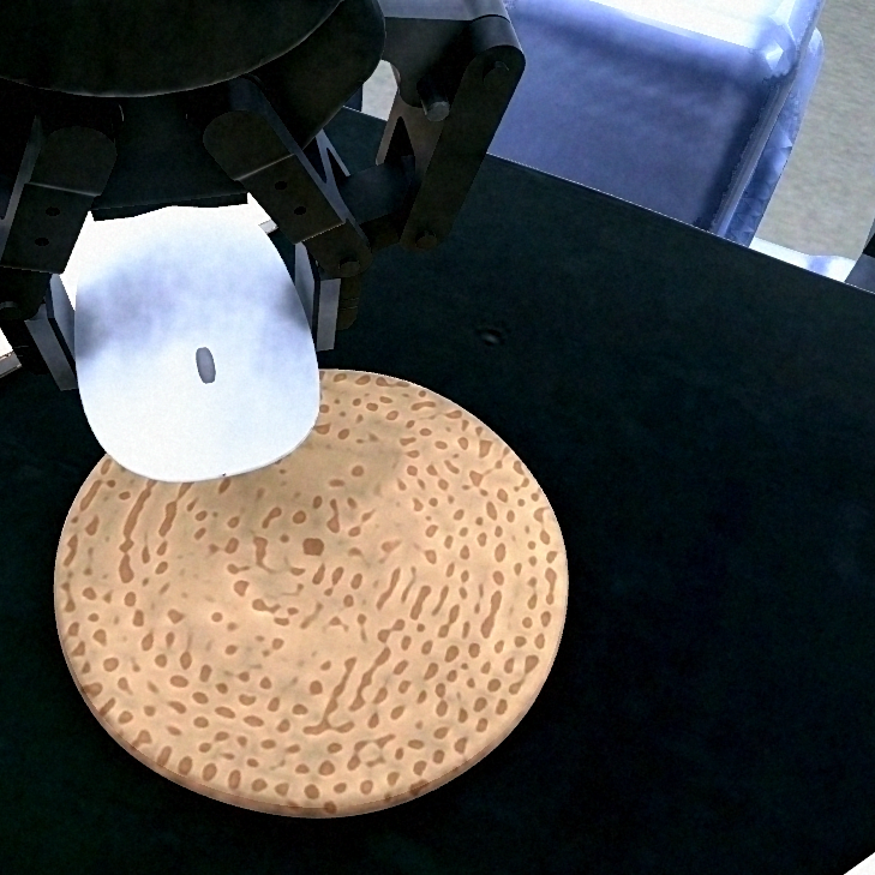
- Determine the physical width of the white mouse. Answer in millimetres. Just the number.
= 60
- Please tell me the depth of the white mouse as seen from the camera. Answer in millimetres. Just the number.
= 215
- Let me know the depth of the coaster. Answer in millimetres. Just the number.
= 244
